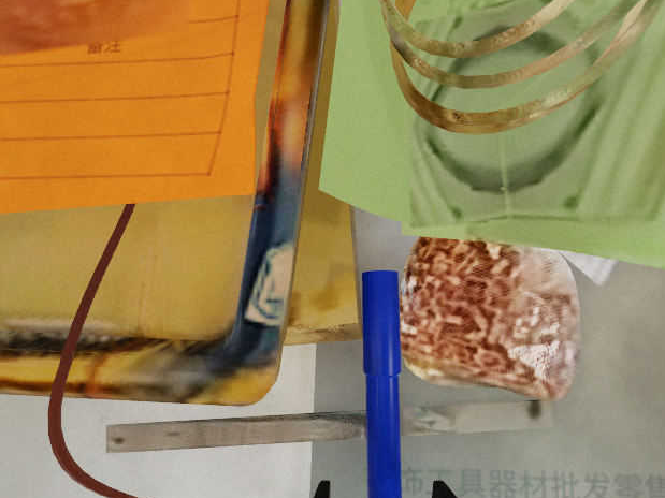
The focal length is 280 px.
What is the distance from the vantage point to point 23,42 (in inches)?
2.52

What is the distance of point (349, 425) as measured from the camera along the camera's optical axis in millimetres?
105

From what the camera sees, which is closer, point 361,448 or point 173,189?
point 173,189

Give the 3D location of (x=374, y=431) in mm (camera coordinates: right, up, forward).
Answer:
(14, -62, 93)

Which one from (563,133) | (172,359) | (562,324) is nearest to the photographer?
(172,359)

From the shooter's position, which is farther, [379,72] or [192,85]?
[379,72]

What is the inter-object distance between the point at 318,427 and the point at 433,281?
0.07m

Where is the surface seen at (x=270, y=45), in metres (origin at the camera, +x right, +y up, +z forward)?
(-0.014, 0.047, 0.067)

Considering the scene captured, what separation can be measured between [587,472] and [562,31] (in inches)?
5.95

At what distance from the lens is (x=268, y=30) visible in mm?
68

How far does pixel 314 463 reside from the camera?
10.6 centimetres

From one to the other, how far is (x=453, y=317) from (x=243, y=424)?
87 millimetres

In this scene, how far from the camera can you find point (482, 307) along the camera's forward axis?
0.318 feet

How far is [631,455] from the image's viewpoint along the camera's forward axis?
0.331 ft

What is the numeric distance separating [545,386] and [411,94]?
11.3cm

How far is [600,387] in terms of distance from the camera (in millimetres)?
105

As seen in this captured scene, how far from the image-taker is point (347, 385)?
0.358 feet

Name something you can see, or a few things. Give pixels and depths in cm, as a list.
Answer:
- blue pen (378, 468): 9.0 cm
- reddish-brown cable (58, 395): 4.7 cm
- gold bangle (415, 61): 8.2 cm
- metal ruler (160, 430): 10.8 cm
